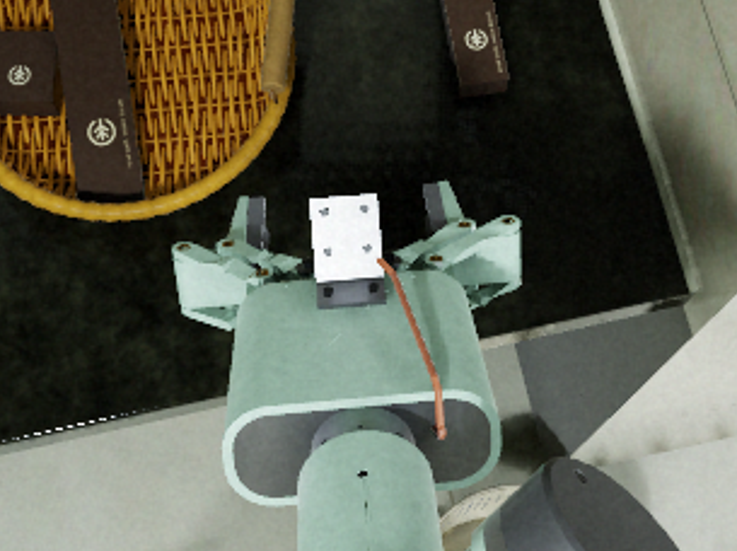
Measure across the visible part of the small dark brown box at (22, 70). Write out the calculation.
Physical span ≈ 5.2 cm
Edge pixels: (22, 31), (22, 116)
Apparent span = 116 - 31 = 85 px
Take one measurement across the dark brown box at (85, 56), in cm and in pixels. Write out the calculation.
Physical span ≈ 3.9 cm
Edge pixels: (58, 60), (122, 51)
Apparent span = sqrt((122 - 58)^2 + (60 - 51)^2) = 65 px
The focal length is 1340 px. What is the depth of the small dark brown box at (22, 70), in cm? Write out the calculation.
Distance = focal length * physical span / apparent span = 1340 * 5.2 / 85 = 82.0 cm
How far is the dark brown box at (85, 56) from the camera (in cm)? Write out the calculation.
Distance = focal length * physical span / apparent span = 1340 * 3.9 / 65 = 80.4 cm
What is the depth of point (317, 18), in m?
0.870
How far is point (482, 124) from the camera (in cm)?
85.2
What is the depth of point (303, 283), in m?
0.548
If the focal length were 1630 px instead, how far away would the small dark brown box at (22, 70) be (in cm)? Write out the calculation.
Distance = focal length * physical span / apparent span = 1630 * 5.2 / 85 = 99.7 cm
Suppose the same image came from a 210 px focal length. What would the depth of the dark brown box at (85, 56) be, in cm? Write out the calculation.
Distance = focal length * physical span / apparent span = 210 * 3.9 / 65 = 12.6 cm
